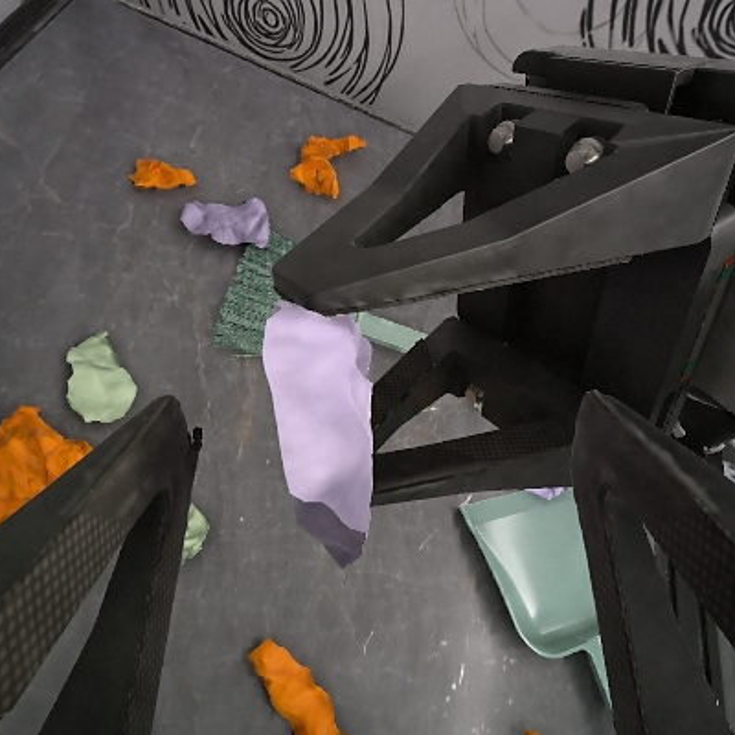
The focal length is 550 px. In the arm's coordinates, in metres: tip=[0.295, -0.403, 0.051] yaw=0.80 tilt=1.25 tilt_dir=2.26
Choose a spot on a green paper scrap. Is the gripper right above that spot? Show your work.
Green paper scrap: pixel (111, 395)
Where the gripper would land: (338, 469)
Offset right in the image: about -0.093 m
Offset up in the image: about 0.129 m
Image right, in the arm's axes = (cos(yaw), sin(yaw)) = (cos(0.80), sin(0.80)) = (0.697, 0.717)
Image up, in the arm's axes = (-sin(yaw), cos(yaw)) = (-0.717, 0.697)
Move = offset right * image right + offset up * image up = -0.093 * (0.697, 0.717) + 0.129 * (-0.717, 0.697) = (-0.157, 0.023) m
Target = tip + move = (0.295, -0.403) + (-0.157, 0.023) = (0.138, -0.380) m
Distance to move = sqrt((-0.157)^2 + 0.023^2) = 0.159 m
Lined up (within 0.02 m)? 0.159 >= 0.02, so no
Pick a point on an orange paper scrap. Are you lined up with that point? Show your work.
Orange paper scrap: pixel (289, 695)
Where the gripper would land: (338, 469)
Offset right in the image: about 0.049 m (measured parallel to the ground, though from here the point appears left of the landing spot)
Offset up in the image: about -0.060 m
Image right, in the arm's axes = (cos(yaw), sin(yaw)) = (cos(0.80), sin(0.80)) = (0.697, 0.717)
Image up, in the arm's axes = (-sin(yaw), cos(yaw)) = (-0.717, 0.697)
Move = offset right * image right + offset up * image up = 0.049 * (0.697, 0.717) + (-0.060) * (-0.717, 0.697) = (0.077, -0.007) m
Target = tip + move = (0.295, -0.403) + (0.077, -0.007) = (0.372, -0.410) m
Distance to move = sqrt(0.077^2 + (-0.007)^2) = 0.077 m
Lined up (within 0.02 m)? 0.077 >= 0.02, so no
